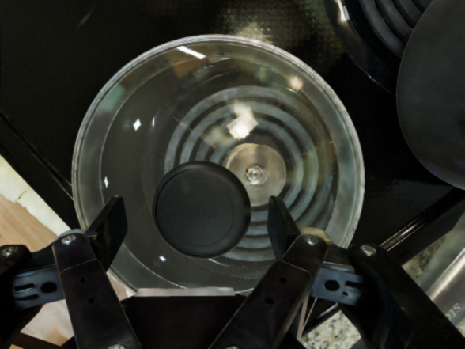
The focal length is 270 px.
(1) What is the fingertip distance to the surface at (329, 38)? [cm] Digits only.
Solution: 16.9
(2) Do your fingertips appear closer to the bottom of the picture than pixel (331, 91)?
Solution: yes
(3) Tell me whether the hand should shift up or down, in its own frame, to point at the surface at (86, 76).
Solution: up
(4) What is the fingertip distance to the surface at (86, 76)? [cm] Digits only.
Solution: 14.7
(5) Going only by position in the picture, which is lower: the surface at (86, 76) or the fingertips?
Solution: the fingertips
